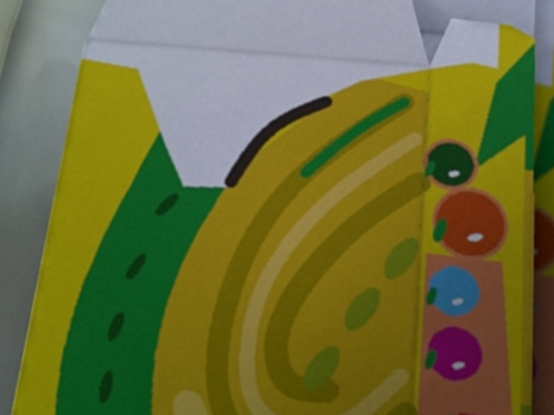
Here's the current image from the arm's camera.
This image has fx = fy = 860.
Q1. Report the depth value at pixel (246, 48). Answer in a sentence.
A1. The depth is 137 millimeters.

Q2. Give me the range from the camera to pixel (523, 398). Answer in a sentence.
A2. The depth is 119 millimeters.

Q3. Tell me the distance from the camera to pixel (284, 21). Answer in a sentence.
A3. I'd say 138 millimeters.

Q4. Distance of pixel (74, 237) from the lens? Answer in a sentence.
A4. The camera is 127 millimeters from pixel (74, 237).

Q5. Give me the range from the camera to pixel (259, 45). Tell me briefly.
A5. About 137 millimeters from the camera.

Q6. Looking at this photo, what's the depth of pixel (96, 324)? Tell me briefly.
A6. Roughly 123 millimeters from the viewpoint.

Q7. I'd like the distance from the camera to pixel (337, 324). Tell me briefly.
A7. Close to 122 millimeters.

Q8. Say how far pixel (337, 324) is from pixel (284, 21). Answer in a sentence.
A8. The distance is about 49 millimeters.

